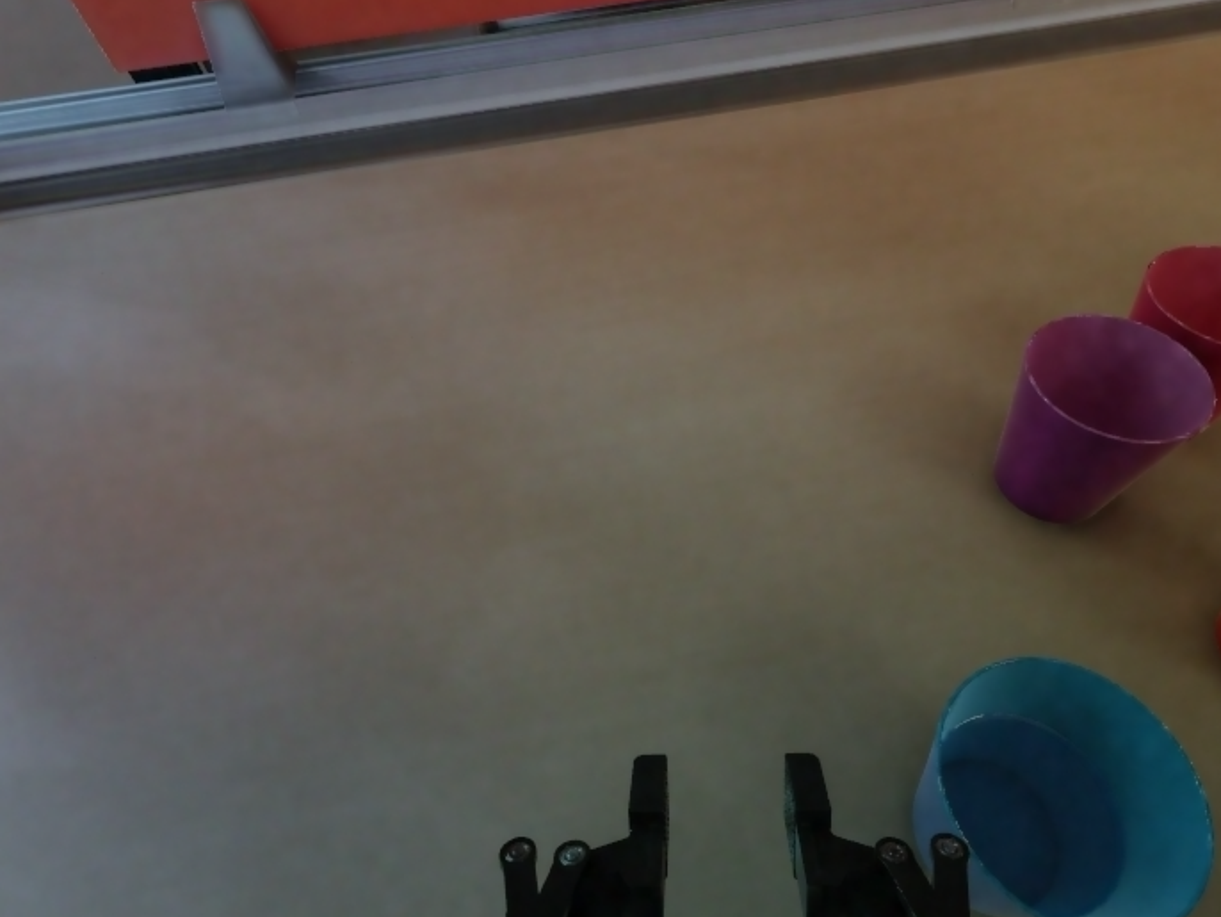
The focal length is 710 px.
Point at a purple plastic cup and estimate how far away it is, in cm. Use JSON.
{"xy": [1072, 444], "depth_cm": 29.6}
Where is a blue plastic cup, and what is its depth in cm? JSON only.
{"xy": [1095, 762], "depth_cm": 24.1}
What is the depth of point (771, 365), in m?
0.424
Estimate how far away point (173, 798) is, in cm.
28.7
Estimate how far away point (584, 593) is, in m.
0.336
